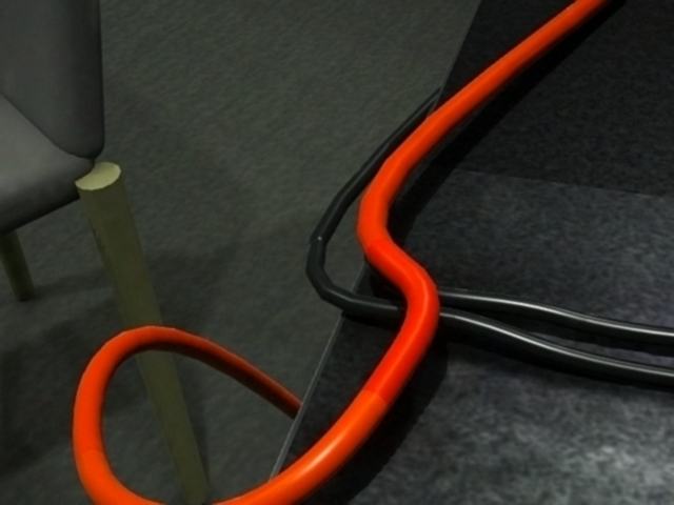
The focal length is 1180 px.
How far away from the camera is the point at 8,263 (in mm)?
1477

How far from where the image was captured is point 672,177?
33.8cm

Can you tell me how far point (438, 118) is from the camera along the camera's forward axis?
0.334 m

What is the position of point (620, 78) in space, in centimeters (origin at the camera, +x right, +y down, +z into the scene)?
(9.1, -5.6, 37.8)

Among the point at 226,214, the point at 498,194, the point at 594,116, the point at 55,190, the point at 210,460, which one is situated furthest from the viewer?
the point at 226,214

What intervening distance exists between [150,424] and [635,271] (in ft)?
3.607

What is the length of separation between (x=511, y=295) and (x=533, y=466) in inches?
2.21

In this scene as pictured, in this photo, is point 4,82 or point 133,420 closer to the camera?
point 4,82

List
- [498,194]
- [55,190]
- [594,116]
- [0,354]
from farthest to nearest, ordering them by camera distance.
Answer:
[0,354] → [55,190] → [594,116] → [498,194]

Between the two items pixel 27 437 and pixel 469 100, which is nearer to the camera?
pixel 469 100

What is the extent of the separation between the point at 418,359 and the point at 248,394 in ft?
3.700

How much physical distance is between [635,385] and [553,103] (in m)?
0.120

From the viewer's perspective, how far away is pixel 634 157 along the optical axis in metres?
0.346

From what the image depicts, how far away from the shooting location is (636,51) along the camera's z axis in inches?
15.36

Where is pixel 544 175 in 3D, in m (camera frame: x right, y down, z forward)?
(0.060, -0.022, 0.342)

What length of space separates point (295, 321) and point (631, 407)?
47.28 inches

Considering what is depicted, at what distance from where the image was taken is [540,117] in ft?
1.196

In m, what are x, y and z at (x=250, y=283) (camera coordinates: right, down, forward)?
(-0.113, 0.040, 1.527)

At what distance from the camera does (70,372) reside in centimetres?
142.3

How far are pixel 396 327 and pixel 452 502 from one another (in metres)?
0.056

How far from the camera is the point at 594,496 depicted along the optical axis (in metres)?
0.255

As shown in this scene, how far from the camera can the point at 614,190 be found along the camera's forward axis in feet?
1.098
